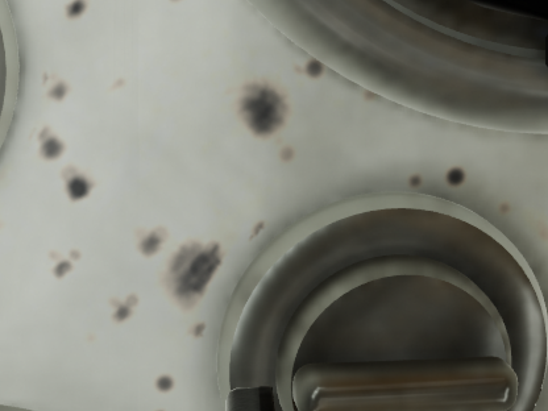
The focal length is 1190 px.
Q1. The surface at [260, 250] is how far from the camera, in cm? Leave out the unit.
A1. 18.1

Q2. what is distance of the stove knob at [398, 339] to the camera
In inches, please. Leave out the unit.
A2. 6.9

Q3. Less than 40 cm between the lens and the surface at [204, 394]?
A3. Yep.

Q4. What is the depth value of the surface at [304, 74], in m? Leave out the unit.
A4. 0.175

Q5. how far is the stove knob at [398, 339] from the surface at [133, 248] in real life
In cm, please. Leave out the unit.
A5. 4.2

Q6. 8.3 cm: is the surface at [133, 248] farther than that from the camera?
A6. Yep.

